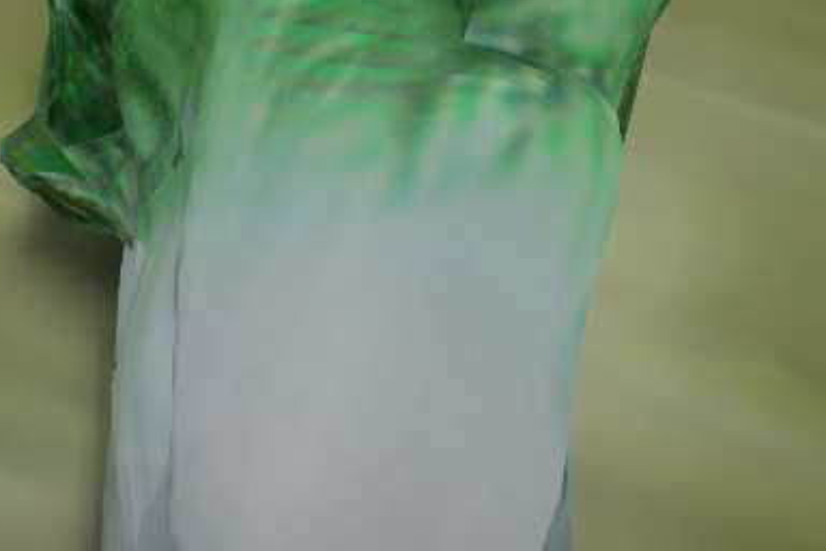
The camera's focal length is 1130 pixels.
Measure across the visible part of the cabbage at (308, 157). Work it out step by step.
Physical size ≈ 10.5 cm
Endpoints: (0, 154), (621, 161)
Apparent size = √((621 − 0)² + (161 − 154)²) = 621 px
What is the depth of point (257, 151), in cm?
17.2
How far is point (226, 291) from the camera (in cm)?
16.9
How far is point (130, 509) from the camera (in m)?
0.17
